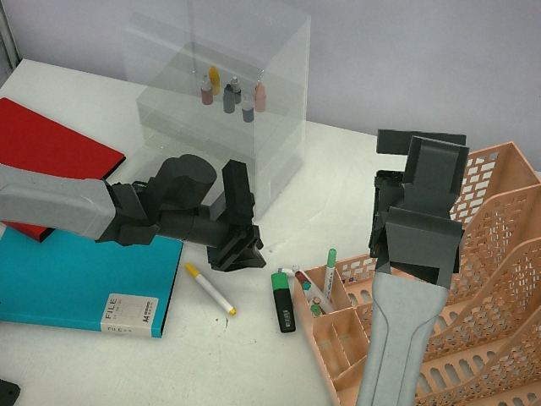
### how far is the white pen at pixel <204, 283> from the point at <0, 364> in real life
I need it in feet. No need to be exact.
Looks like 1 foot.

### Compute the depth of the point at <134, 212> in camera coordinates. I need it in feet. No need to be exact.
The depth is 3 feet.

### How far back from the lens is the white pen at pixel <204, 283> (feet)? No need to be exact.
The depth is 4 feet.

